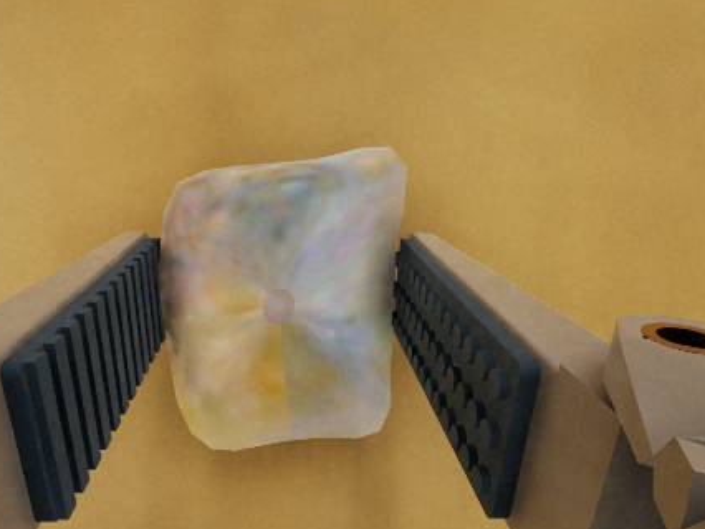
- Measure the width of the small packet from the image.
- 0.043 meters
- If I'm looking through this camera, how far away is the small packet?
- 0.095 meters
